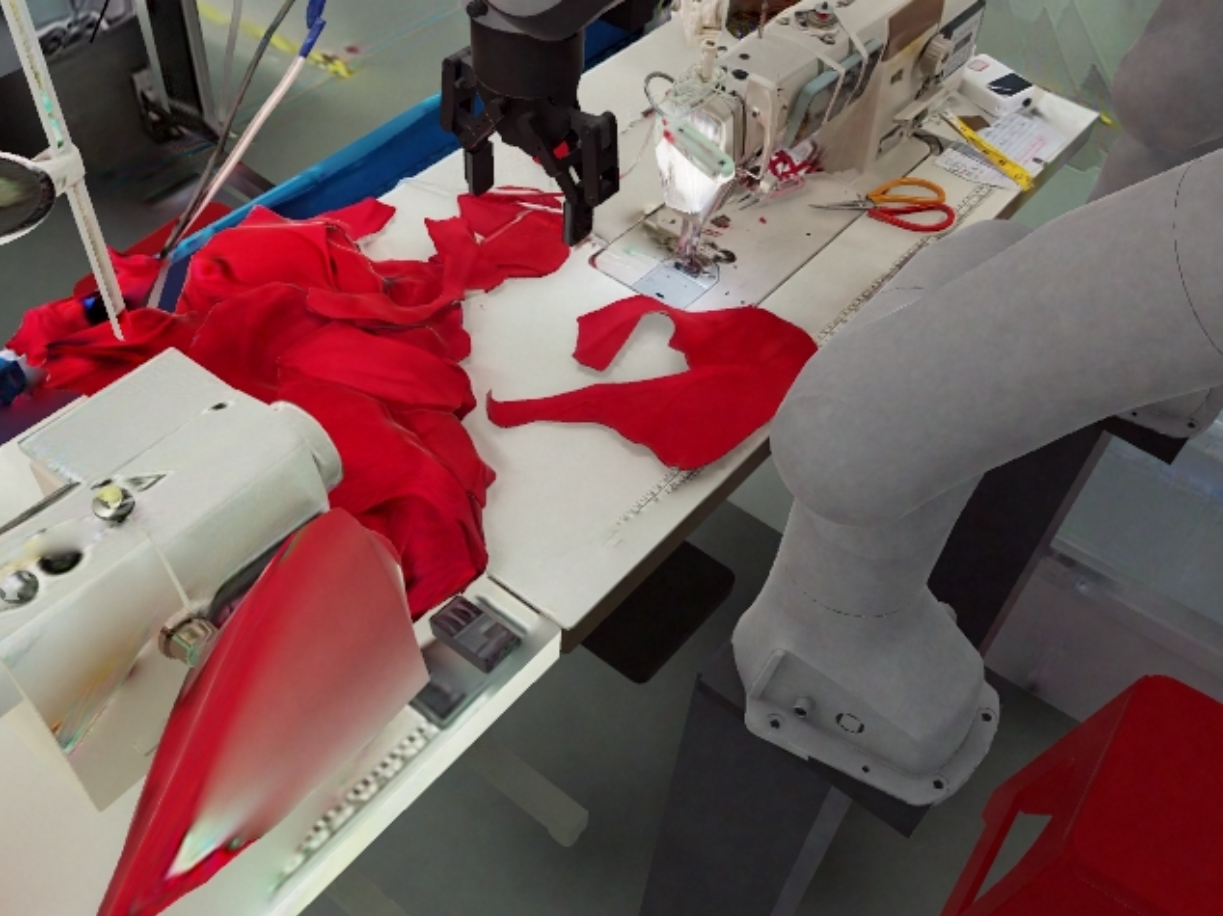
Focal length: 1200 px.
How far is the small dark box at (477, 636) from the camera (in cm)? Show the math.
Actual size ≈ 6.8 cm
Opposite edges: (439, 609), (505, 657)
Apparent size = sqrt((505 - 439)^2 + (657 - 609)^2) = 82 px
Depth = focal length * actual size / apparent size = 1200 * 6.8 / 82 = 99.5 cm
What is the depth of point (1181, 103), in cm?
93.5
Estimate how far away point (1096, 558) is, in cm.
169.2
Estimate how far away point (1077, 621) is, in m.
1.76
